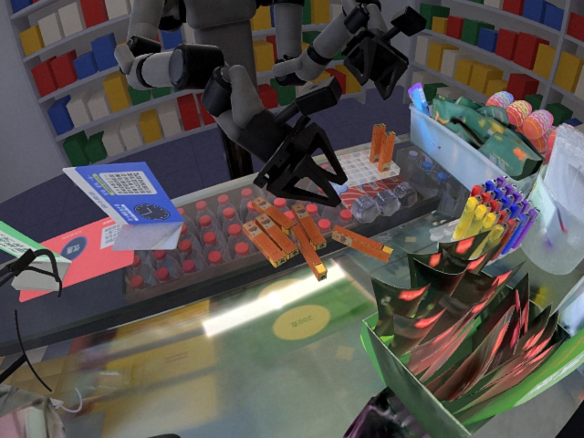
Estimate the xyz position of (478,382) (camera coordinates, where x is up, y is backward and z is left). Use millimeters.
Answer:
(-171, -239, -195)

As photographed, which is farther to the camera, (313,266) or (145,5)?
(145,5)

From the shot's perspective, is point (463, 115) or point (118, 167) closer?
point (118, 167)

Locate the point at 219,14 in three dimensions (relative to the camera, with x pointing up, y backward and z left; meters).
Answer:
(0.551, -0.663, 0.195)

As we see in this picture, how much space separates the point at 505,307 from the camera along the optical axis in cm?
21.9

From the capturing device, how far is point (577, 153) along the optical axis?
9.52 inches

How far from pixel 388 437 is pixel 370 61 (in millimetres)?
461

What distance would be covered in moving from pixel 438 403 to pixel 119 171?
36.8cm

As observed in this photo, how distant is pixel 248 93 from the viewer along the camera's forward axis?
329 mm

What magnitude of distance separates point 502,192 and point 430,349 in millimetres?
252

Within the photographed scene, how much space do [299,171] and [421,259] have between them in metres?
0.158

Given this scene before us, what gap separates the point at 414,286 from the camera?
0.258 m

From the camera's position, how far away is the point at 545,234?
30.4 cm

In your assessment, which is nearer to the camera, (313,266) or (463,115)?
(313,266)

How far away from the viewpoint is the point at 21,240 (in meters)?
0.280

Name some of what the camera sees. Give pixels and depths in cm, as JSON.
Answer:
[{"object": "slim orange box", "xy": [346, 236], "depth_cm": 37.6}, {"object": "green snack bag", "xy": [513, 166], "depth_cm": 35.5}, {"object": "dark packet", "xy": [407, 336], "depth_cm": 22.3}, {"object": "red rectangular card", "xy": [88, 264], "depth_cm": 37.8}, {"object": "blue sign", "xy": [141, 194], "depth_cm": 34.8}]

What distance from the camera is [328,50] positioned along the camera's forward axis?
1.952 ft

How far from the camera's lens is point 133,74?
0.445 metres
